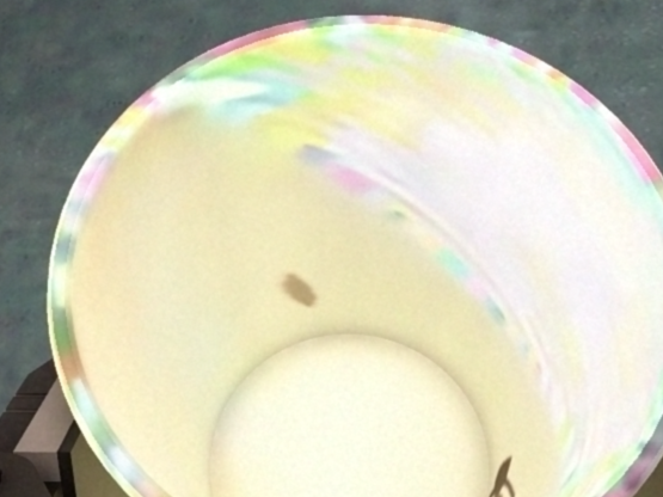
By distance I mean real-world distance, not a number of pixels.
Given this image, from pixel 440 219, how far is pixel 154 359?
5.2cm

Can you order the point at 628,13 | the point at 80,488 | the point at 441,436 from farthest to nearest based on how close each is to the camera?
1. the point at 628,13
2. the point at 441,436
3. the point at 80,488

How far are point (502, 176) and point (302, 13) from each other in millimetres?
179

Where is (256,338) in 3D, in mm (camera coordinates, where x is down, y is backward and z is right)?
(17, -191, -14)

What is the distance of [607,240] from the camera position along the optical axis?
137 mm

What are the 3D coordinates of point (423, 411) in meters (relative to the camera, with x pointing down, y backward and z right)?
(0.032, -0.195, 0.018)

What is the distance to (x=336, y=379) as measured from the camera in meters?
0.20

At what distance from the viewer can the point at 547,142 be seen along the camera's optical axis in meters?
0.14

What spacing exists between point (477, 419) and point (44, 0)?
0.21 metres

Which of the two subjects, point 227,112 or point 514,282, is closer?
point 227,112

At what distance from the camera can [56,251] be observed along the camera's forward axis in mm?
118

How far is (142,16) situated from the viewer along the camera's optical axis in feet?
1.04

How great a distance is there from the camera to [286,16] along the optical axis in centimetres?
31.4

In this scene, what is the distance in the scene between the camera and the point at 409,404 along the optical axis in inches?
7.70

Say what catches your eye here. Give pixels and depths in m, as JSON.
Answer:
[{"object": "white paper cup", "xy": [327, 400], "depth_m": 0.196}]

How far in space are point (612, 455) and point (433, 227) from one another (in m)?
0.06

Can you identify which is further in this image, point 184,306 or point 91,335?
point 184,306

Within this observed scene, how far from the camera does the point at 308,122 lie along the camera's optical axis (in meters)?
0.15
